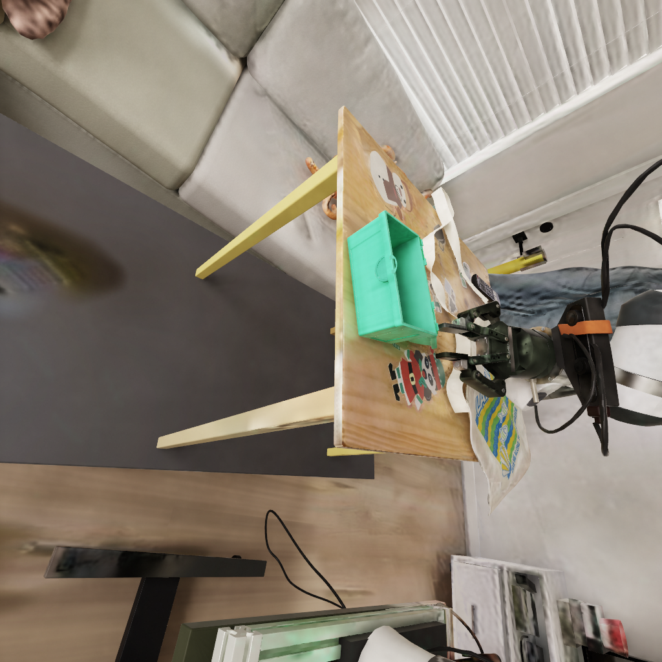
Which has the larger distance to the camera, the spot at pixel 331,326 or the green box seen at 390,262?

the spot at pixel 331,326

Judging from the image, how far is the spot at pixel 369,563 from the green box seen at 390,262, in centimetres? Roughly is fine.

174 centimeters

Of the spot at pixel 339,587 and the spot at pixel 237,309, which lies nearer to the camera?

the spot at pixel 237,309

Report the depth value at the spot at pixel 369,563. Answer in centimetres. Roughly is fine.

163 centimeters

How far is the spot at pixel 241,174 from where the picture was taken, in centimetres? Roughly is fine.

106 centimeters

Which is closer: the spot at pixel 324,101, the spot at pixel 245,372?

the spot at pixel 245,372

